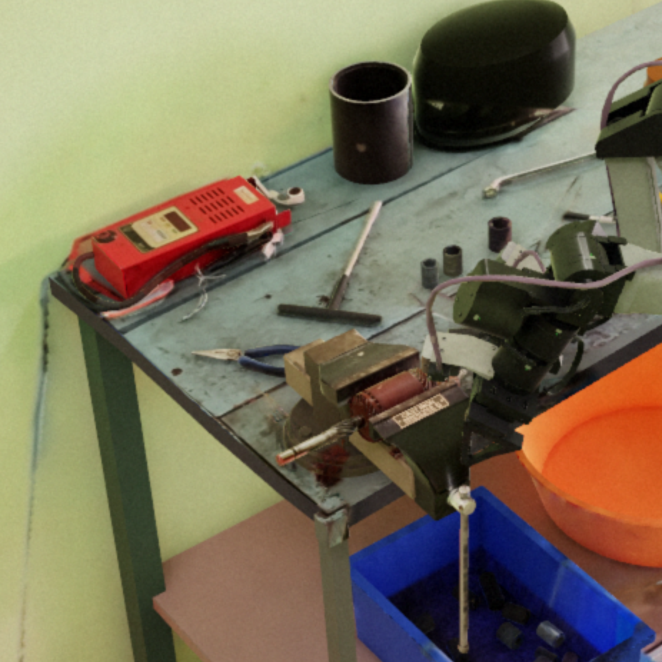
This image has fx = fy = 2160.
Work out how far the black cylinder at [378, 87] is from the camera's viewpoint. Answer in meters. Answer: 3.34 m.
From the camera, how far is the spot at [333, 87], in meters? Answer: 3.29 m.
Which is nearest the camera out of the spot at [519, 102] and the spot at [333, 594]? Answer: The spot at [333, 594].
